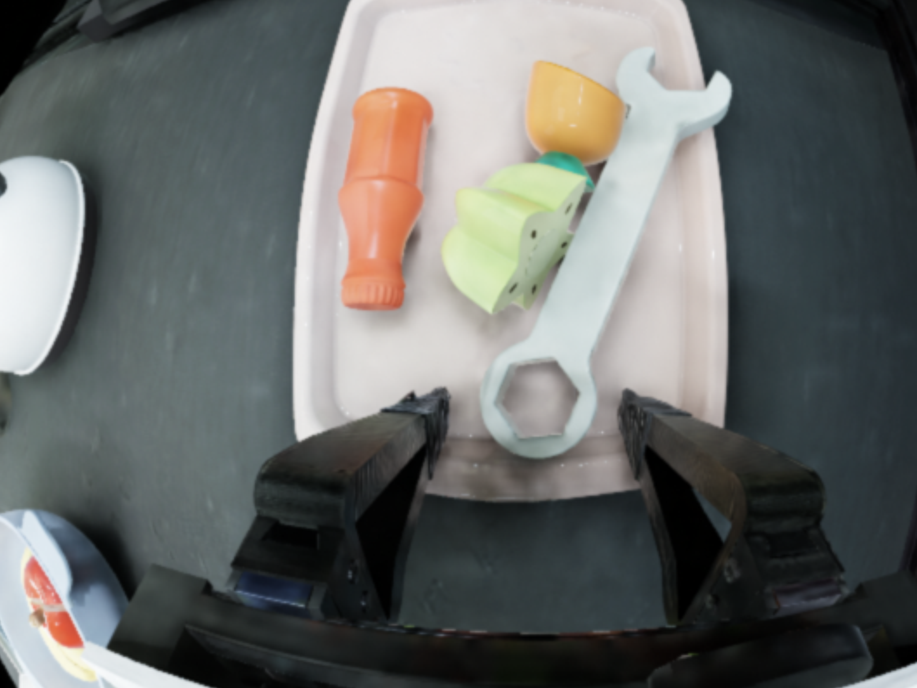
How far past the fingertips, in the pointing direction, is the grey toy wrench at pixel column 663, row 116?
40 mm more.
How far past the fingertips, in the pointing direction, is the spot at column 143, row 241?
37 mm more.
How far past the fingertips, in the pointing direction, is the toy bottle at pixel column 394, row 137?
22 mm more.
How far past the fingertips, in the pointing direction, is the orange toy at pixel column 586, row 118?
20 mm more.
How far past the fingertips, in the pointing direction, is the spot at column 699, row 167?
39 mm more.
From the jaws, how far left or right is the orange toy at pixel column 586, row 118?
About 15 mm right, I think.
